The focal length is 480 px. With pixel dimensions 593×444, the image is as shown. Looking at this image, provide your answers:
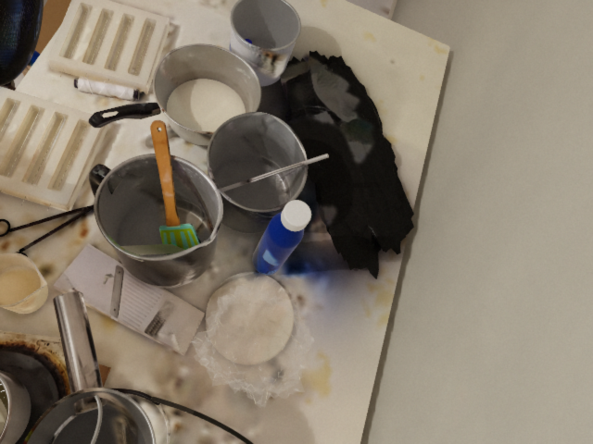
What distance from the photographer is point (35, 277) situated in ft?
2.280

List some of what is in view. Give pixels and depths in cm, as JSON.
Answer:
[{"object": "spatula", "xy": [161, 146], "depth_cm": 69.3}, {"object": "silver saucepan", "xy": [193, 99], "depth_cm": 90.3}, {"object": "blue bottle", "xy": [290, 220], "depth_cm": 61.7}, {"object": "black plastic bag", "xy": [349, 193], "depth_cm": 89.5}]

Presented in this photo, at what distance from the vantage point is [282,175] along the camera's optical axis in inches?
35.09

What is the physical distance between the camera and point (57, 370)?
0.668 m

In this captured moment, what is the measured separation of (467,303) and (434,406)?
143mm

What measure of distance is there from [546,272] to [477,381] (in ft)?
0.495

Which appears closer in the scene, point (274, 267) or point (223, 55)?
point (274, 267)

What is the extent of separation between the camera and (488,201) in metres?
0.693

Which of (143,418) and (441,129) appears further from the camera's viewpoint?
(441,129)

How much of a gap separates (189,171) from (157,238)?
0.145 metres

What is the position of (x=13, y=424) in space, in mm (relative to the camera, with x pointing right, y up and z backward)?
(-333, -238, -559)

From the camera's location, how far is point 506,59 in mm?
823

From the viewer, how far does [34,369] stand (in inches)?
25.73

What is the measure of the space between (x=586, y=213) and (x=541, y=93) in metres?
0.251

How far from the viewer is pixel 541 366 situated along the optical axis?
1.517 ft

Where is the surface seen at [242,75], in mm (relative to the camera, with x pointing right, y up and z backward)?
(-102, 275, -890)

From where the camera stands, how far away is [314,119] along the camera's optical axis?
0.934 metres

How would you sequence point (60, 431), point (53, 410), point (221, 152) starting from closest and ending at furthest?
point (53, 410) → point (60, 431) → point (221, 152)
